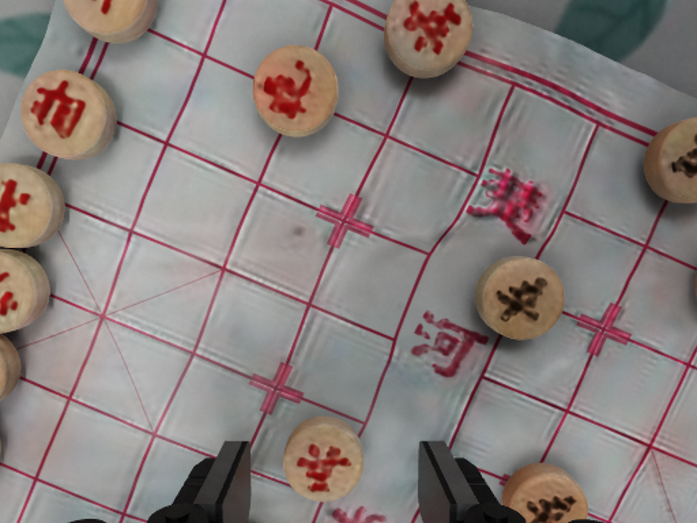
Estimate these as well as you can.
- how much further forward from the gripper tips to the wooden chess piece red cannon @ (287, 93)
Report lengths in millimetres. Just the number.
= 9
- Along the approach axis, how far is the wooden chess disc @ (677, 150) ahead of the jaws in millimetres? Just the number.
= 9
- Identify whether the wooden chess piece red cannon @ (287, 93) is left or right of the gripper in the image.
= left
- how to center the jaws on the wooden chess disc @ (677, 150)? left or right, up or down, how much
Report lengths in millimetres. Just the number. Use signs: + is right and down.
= [99, -94]
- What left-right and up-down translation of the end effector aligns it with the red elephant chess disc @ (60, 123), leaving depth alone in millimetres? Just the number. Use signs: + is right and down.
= [-78, -101]
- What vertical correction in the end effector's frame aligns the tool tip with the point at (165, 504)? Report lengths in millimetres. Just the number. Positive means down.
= 18
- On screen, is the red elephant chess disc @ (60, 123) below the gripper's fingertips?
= no
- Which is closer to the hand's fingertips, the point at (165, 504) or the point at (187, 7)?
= point at (165, 504)
